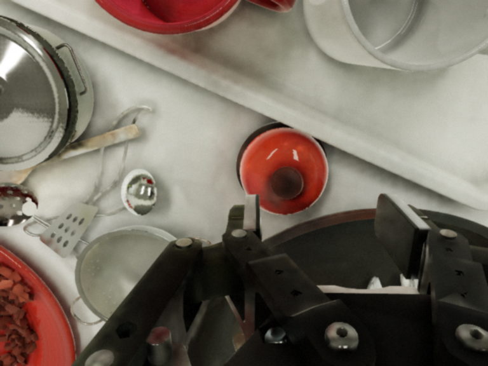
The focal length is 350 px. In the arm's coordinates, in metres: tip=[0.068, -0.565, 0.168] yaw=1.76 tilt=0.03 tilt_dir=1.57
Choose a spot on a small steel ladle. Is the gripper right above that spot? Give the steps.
Small steel ladle: at (133, 191)
Spot straight below the gripper: (295, 163)
Offset right in the picture ~ -0.120 m
Offset up in the picture ~ -0.026 m
Picture right, in the arm's axes = (cos(yaw), sin(yaw)) = (cos(1.76), sin(1.76)) = (-0.188, 0.982)
Picture up, in the arm's axes = (-sin(yaw), cos(yaw)) = (-0.982, -0.188)
Move = offset right * picture right + offset up * picture up = -0.120 * (-0.188, 0.982) + (-0.026) * (-0.982, -0.188) = (0.048, -0.113) m
Target = tip + move = (0.068, -0.565) + (0.048, -0.113) = (0.116, -0.678) m
Distance to move = sqrt(0.048**2 + (-0.113)**2) = 0.123 m
Lined up (within 0.02 m)? 0.123 >= 0.02, so no
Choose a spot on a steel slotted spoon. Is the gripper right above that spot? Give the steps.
Steel slotted spoon: at (18, 220)
Spot straight below the gripper: (295, 163)
Offset right in the picture ~ -0.227 m
Offset up in the picture ~ -0.058 m
Picture right, in the arm's axes = (cos(yaw), sin(yaw)) = (cos(1.76), sin(1.76)) = (-0.188, 0.982)
Picture up, in the arm's axes = (-sin(yaw), cos(yaw)) = (-0.982, -0.188)
Move = offset right * picture right + offset up * picture up = -0.227 * (-0.188, 0.982) + (-0.058) * (-0.982, -0.188) = (0.100, -0.212) m
Target = tip + move = (0.068, -0.565) + (0.100, -0.212) = (0.168, -0.777) m
Distance to move = sqrt(0.100**2 + (-0.212)**2) = 0.234 m
Lined up (within 0.02 m)? 0.234 >= 0.02, so no
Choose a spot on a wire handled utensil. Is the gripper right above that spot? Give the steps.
Wire handled utensil: at (84, 209)
Spot straight below the gripper: (295, 163)
Offset right in the picture ~ -0.164 m
Offset up in the picture ~ -0.045 m
Picture right, in the arm's axes = (cos(yaw), sin(yaw)) = (cos(1.76), sin(1.76)) = (-0.188, 0.982)
Picture up, in the arm's axes = (-sin(yaw), cos(yaw)) = (-0.982, -0.188)
Move = offset right * picture right + offset up * picture up = -0.164 * (-0.188, 0.982) + (-0.045) * (-0.982, -0.188) = (0.075, -0.153) m
Target = tip + move = (0.068, -0.565) + (0.075, -0.153) = (0.143, -0.718) m
Distance to move = sqrt(0.075**2 + (-0.153)**2) = 0.170 m
Lined up (within 0.02 m)? 0.170 >= 0.02, so no
